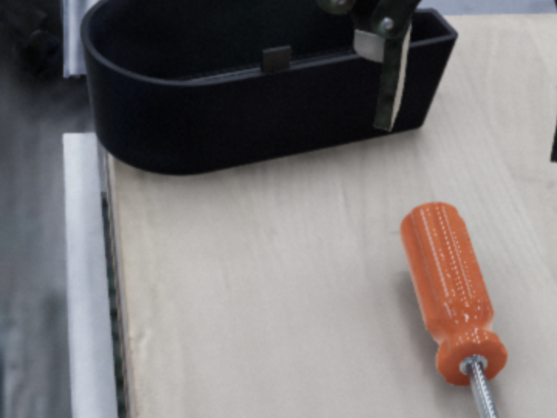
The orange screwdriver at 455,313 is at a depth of 0.701 m.
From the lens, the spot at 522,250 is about 0.780 m away.
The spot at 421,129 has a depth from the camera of 0.854 m.
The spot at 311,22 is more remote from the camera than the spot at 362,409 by 0.196 m.
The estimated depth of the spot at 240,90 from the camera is 0.780 m.
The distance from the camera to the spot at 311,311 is 0.738 m.
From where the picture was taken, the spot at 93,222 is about 0.861 m away.
